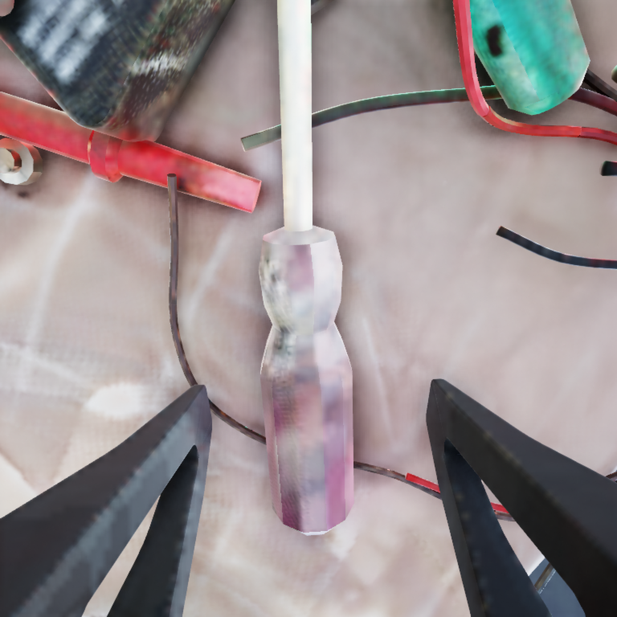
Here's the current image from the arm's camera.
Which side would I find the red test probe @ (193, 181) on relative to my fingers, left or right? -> left
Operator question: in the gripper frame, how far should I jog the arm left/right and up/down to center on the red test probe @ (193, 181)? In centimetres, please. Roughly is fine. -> left: 3, up: 5
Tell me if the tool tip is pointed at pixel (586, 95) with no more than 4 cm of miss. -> no
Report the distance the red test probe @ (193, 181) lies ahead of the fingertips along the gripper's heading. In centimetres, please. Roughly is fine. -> 2
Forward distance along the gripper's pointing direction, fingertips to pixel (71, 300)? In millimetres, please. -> 21
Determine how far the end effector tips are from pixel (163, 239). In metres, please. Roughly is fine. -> 0.06
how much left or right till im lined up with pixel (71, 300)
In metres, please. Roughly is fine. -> left: 0.07
